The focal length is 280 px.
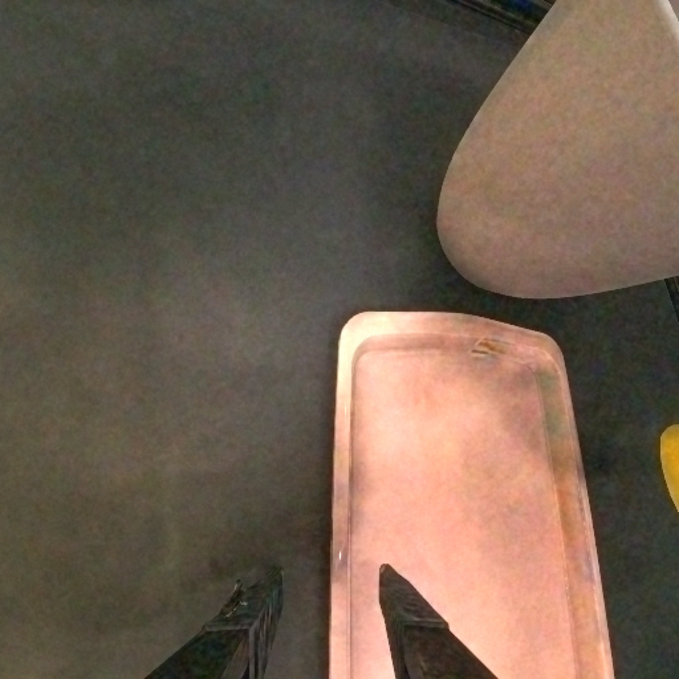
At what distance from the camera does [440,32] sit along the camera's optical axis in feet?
0.701

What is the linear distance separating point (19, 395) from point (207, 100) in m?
0.156

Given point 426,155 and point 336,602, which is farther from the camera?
point 426,155

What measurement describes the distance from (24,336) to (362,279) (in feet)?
0.460

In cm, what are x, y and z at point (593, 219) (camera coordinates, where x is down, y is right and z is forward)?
(-4.1, 8.6, 9.5)

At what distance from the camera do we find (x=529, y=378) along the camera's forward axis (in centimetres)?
17.6

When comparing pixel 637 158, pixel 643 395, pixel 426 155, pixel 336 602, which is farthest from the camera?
pixel 643 395

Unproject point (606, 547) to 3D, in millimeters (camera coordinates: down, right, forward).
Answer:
(128, 165, 172)

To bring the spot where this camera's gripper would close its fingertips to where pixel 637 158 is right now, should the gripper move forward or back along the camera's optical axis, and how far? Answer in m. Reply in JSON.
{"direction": "back", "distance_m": 0.024}

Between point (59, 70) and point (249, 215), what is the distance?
0.098 m

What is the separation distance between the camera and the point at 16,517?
0.091 meters

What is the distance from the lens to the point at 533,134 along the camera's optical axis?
9.6 centimetres

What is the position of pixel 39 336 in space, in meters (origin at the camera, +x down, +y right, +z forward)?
(-0.001, -0.110, 0.102)

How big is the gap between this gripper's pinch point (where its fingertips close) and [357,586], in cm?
2.9

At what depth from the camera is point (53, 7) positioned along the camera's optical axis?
0.127m

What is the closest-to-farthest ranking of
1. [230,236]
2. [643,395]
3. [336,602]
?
[336,602], [230,236], [643,395]

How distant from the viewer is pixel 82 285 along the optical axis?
0.110 metres

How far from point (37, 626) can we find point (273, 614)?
0.245 feet

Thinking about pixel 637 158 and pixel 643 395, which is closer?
pixel 637 158

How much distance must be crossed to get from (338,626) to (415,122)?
0.275m

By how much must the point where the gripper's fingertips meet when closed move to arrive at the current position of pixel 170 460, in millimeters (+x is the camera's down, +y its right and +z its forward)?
(-39, -62, 6)

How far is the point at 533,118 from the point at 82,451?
196mm

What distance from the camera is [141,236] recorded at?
0.120 meters

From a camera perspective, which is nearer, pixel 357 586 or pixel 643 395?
pixel 357 586

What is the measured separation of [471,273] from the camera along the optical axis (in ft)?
0.518

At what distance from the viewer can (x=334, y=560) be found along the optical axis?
0.108m

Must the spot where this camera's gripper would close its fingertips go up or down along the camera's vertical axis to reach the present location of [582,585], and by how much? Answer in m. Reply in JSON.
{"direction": "down", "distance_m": 0.047}
